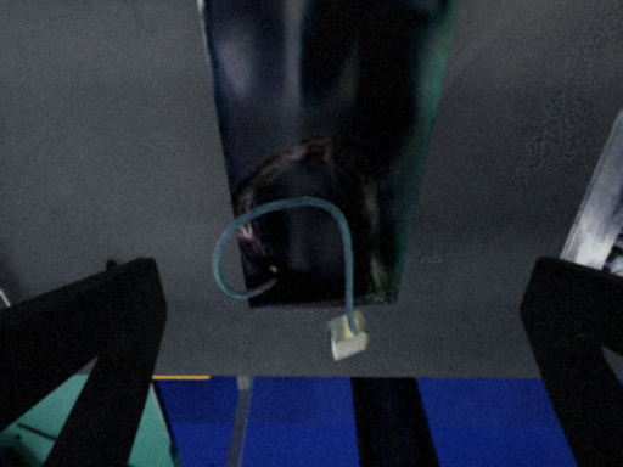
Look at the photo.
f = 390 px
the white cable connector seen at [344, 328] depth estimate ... 128 mm
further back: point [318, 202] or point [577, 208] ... point [577, 208]
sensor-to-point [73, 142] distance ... 186 mm
